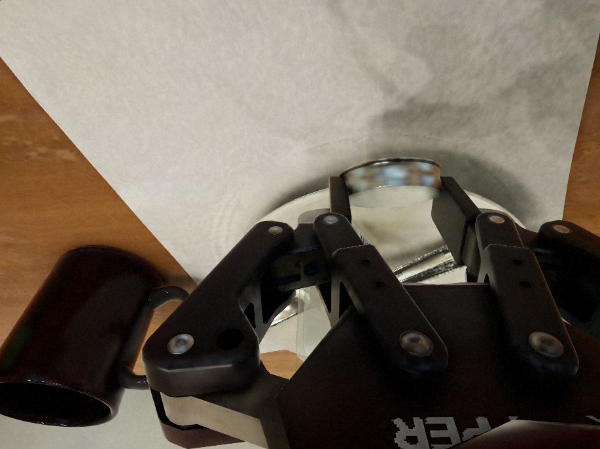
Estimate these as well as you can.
The black mug @ [62, 350], relative to the gripper: left side or right side?
Answer:
Left.
Measure how far the black mug @ [62, 350] sits above or below the gripper's centerline in the wrist view. Round it.
Answer:
Down: 11 cm.
If we only count the gripper's forward direction, how far is the black mug @ [62, 350] from the fingertips? Round it.
Answer:
1 cm.
